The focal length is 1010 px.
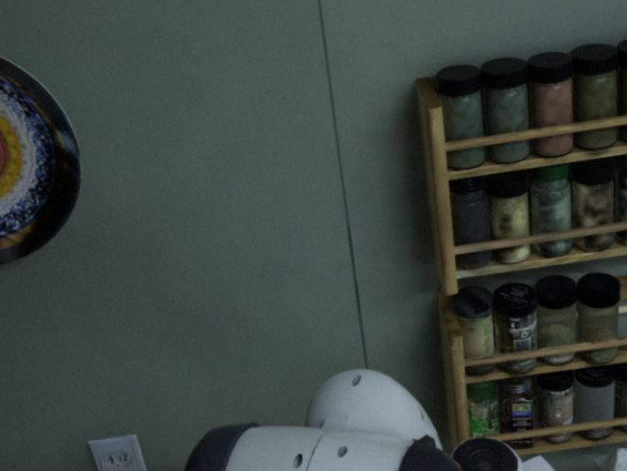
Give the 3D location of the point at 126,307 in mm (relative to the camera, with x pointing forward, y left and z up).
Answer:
(1278, 236, -91)

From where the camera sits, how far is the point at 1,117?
1134 millimetres

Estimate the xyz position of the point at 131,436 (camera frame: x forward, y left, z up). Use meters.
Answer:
(1.379, 0.248, -0.274)

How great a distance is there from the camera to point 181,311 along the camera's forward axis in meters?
1.284

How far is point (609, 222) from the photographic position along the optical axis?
3.836ft

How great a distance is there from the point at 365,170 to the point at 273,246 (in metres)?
0.149

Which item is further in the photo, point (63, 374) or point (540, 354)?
point (63, 374)

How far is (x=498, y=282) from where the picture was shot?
128.4 centimetres

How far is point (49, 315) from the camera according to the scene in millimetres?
1279

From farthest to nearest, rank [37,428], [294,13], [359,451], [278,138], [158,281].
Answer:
[37,428], [158,281], [278,138], [294,13], [359,451]

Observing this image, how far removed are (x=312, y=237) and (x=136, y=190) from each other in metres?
0.218

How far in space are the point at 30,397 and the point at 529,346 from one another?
0.651 metres

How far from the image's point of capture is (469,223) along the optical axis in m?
1.158

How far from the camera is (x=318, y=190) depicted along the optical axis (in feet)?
3.961

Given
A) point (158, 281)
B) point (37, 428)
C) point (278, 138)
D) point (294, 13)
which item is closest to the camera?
point (294, 13)

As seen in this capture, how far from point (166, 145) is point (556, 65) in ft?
1.455

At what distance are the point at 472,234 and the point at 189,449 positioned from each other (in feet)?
1.695

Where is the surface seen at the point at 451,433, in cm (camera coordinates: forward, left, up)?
(135.8, -18.5, -26.4)

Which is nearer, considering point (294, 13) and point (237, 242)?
point (294, 13)

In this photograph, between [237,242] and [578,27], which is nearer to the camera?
[578,27]

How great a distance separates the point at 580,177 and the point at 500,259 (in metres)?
0.132

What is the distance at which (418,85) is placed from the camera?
1.125 meters

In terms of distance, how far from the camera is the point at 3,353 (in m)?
1.304
